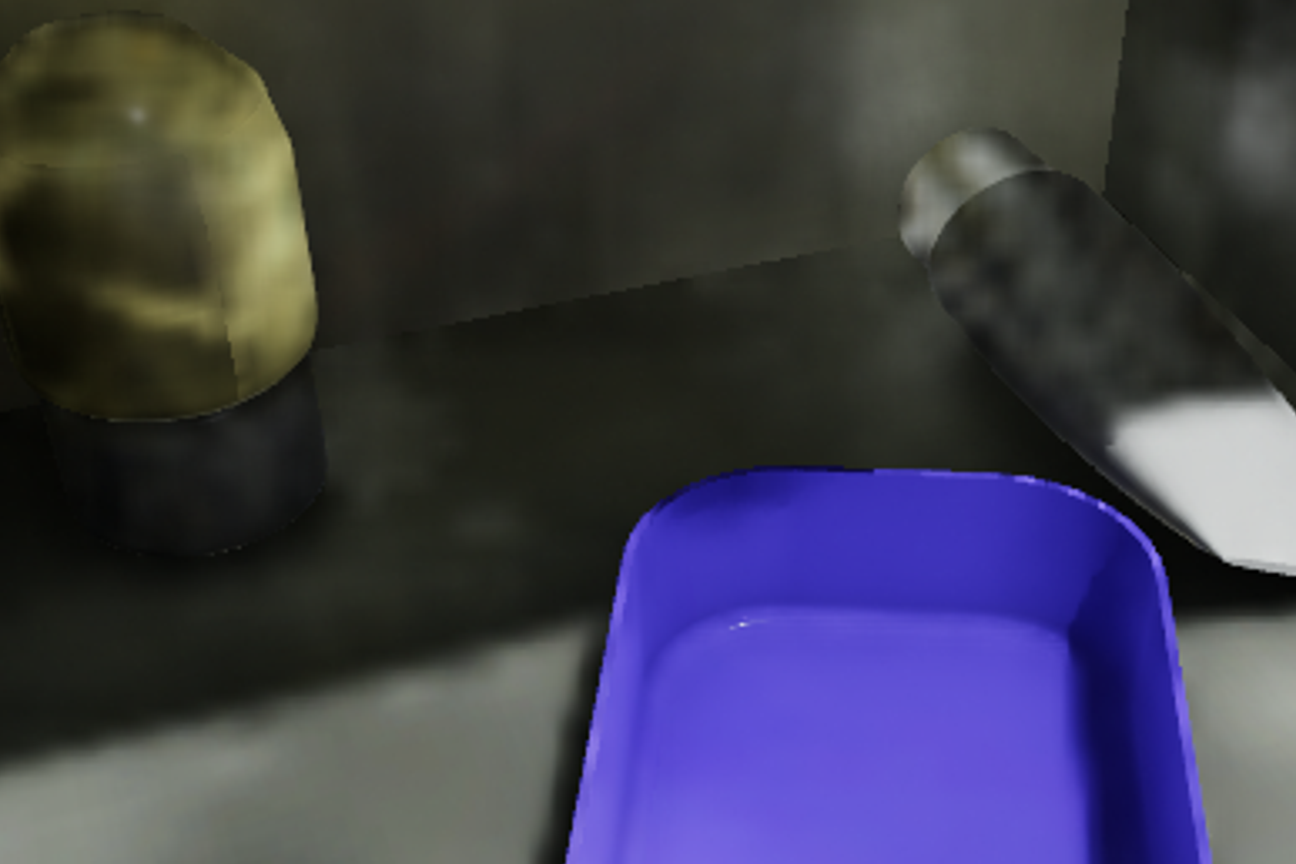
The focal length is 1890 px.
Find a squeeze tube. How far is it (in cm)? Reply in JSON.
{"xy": [1187, 383], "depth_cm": 27.7}
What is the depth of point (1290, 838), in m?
0.239
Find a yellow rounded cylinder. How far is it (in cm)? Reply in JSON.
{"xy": [105, 226], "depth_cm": 23.5}
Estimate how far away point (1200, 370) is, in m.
0.281
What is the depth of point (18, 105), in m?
0.233
